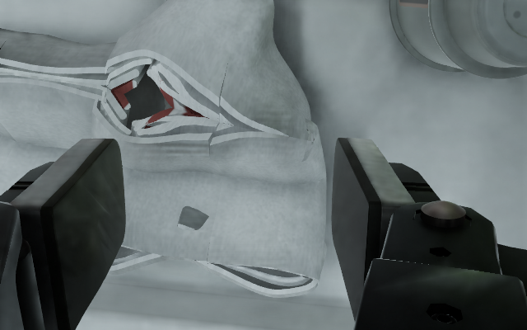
Check whether the end effector's approach axis comes within 2 inches of the spot at pixel (328, 136). Return a boolean.
true
Right or left: which way to slide the gripper toward the spot at pixel (166, 256)?
I'm going with left.
How far forward is the spot at pixel (328, 136), measured from the fingertips along where the gripper points, in inches? Round it.
The spot at pixel (328, 136) is 4 inches ahead.
